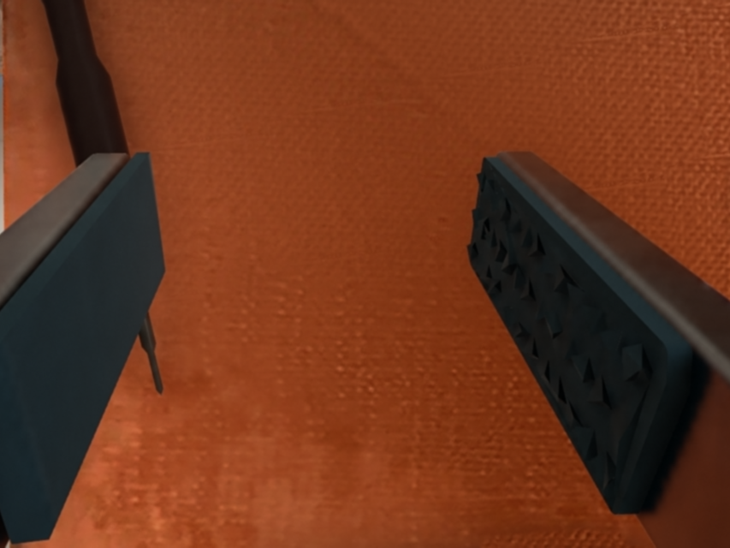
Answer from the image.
Sideways distance, fingertips to pixel <43, 0>? (in cm) Use signs: + is left.
=> 6.6
Sideways distance, fingertips to pixel <60, 98>? (in cm) Count left as positive.
=> 6.2
Sideways distance, fingertips to pixel <115, 139>? (in cm) Use signs: + is left.
=> 4.9
Please report the up or down distance, in the wrist camera image, between the gripper's pointing line and pixel <60, 98>. (in cm) Use signs: + is up.
=> 0.5
Going by the picture from the wrist, should the gripper shift up or shift down to point at pixel <43, 0>?
=> up
In gripper-forward terms, how far away is pixel <60, 98> from the tips? (in cm)
=> 6.7
Would pixel <115, 139> remain out ahead of the end effector after it moves 3 centimeters forward?
=> Yes.
Would moving the gripper 5.5 centimeters in its pointing direction leave it still before pixel <43, 0>?
=> Yes.
